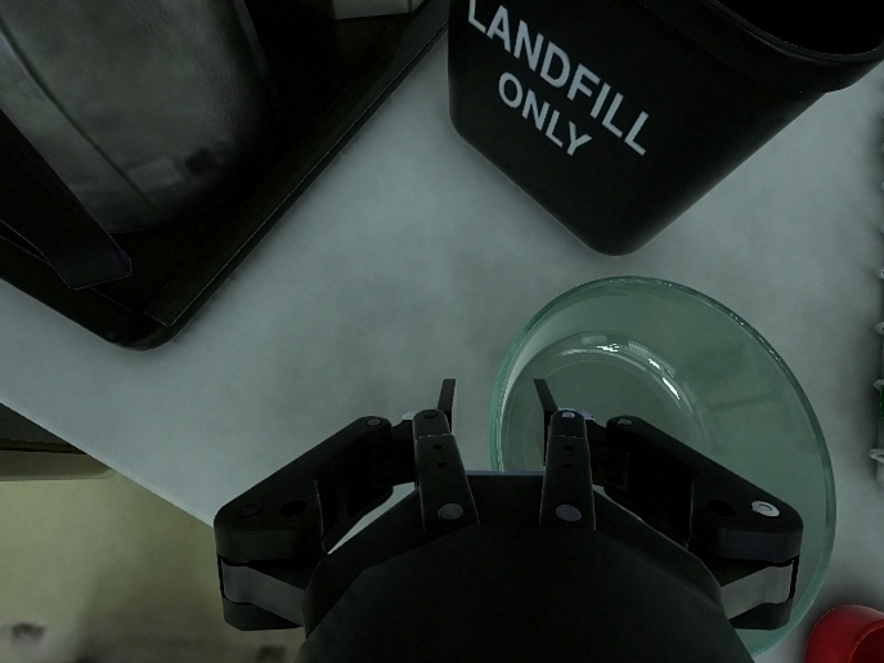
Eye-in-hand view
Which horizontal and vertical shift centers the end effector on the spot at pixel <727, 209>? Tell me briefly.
181 millimeters to the right and 94 millimeters up.
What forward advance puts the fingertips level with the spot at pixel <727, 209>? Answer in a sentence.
That'd be 134 millimeters.
